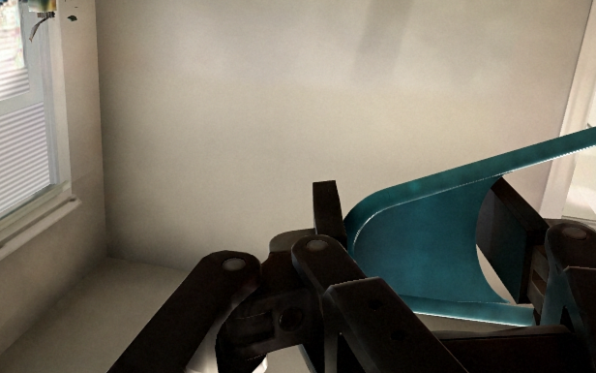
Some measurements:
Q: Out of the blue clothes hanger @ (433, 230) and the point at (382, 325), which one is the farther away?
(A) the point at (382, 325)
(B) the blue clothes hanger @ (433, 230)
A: (B)
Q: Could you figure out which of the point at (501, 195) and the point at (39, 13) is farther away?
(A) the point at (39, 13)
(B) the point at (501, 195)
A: (A)
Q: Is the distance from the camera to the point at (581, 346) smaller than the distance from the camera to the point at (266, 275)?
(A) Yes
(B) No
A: (A)
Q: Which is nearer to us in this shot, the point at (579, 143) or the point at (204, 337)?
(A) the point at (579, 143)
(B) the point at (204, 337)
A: (B)
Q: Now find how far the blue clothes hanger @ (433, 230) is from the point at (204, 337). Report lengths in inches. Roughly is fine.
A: 3 inches
